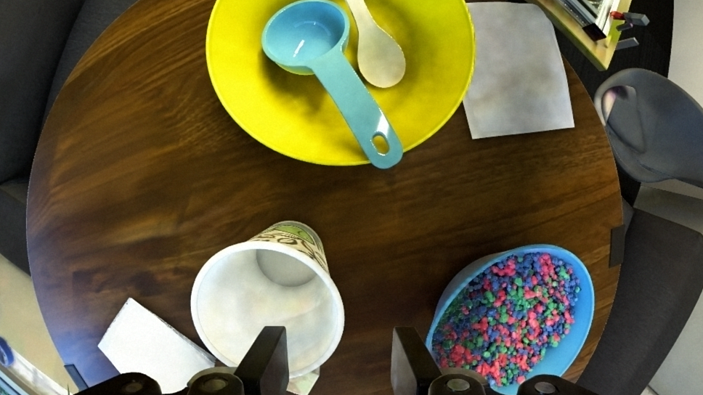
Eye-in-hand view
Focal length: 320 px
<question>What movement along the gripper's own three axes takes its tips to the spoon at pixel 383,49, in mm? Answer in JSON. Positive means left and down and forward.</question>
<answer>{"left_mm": -32, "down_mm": -174, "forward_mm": 133}</answer>
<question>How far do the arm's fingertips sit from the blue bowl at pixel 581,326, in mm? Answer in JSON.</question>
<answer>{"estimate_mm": 275}</answer>
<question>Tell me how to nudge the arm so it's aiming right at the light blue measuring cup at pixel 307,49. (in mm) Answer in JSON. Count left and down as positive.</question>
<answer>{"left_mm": 27, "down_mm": -175}</answer>
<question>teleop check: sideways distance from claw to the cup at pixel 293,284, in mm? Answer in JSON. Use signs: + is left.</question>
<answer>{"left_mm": 44}</answer>
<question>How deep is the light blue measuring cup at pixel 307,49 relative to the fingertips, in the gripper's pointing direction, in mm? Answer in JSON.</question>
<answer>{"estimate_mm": 135}</answer>
